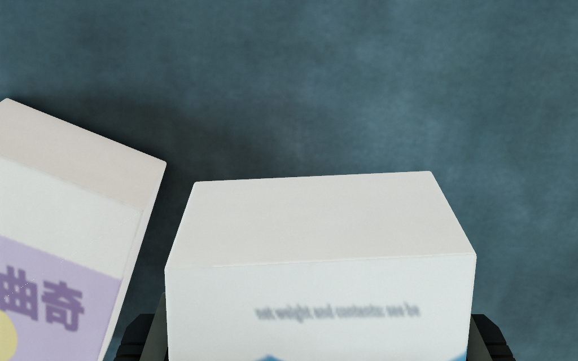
Can you tell me whether the surface at (129,246) or the surface at (272,309) is closer to the camera? -> The surface at (272,309)
Quick one: depth of the surface at (219,54)? -> About 199 millimeters
Which is the far one, the surface at (228,286) or the surface at (141,31)? -> The surface at (141,31)
Tell me the distance between the camera and the surface at (68,174). -> About 179 millimeters
Can you estimate how far the surface at (129,246) is from the surface at (141,31)? -> About 70 millimeters
